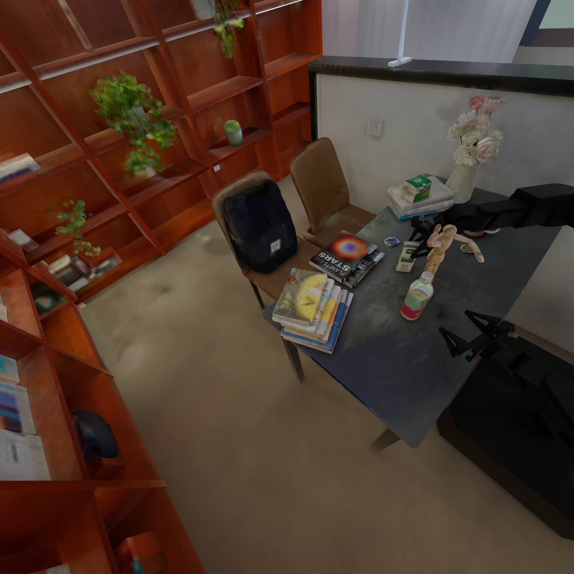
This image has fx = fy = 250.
please estimate depth for the thick white book located at [441, 203]
Measure in meters.
~1.109 m.
Checking: how far is the yellow circle book located at [298, 309] from my camera right now? Measure in meters.
~0.803 m.
how far away is the dark blue backpack located at [272, 228] from the camera in this shot
Measure in meters.
~1.360 m.
Is the separation between point [511, 231] and the camera under 2 m?
Yep.
Need depth of point [413, 404] from the camera. Measure in meters.
~0.697 m.
Of point [461, 262] and point [99, 442], which one is farther from the camera?
Point [99, 442].
For this image, is the camera closer to point [296, 284] or not, when compared with point [259, 266]?
Yep.
Report the depth value at point [527, 427]. Measure in meters.
~1.038 m.
